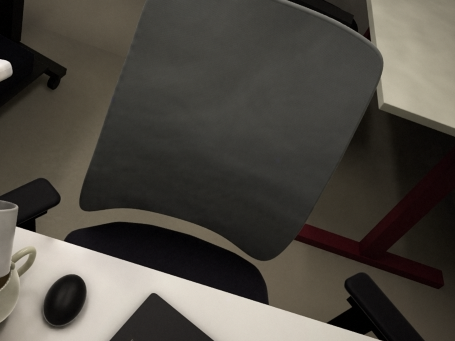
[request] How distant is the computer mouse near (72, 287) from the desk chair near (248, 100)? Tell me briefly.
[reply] Just about 0.467 m.
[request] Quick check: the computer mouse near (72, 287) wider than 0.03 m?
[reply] yes
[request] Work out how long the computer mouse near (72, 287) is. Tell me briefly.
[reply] I'd say 0.089 m.
